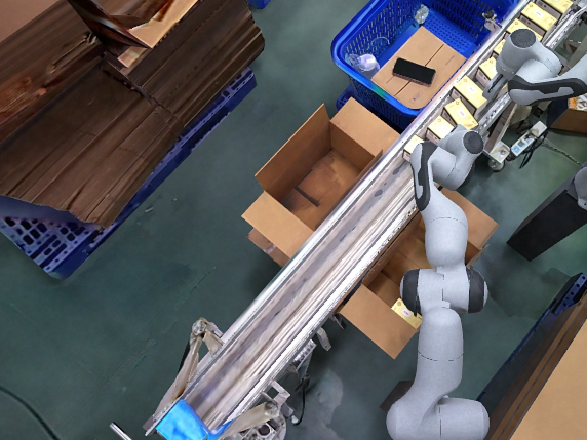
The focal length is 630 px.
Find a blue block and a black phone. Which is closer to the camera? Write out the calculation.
Blue block: at (191, 427), depth ≈ 180.7 cm
Black phone: at (424, 73), depth ≈ 250.6 cm
Compare the depths: 180.7 < 250.6
Closer to the camera: blue block
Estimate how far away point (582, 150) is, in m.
3.159
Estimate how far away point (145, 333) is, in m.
2.753
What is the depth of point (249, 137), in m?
3.081
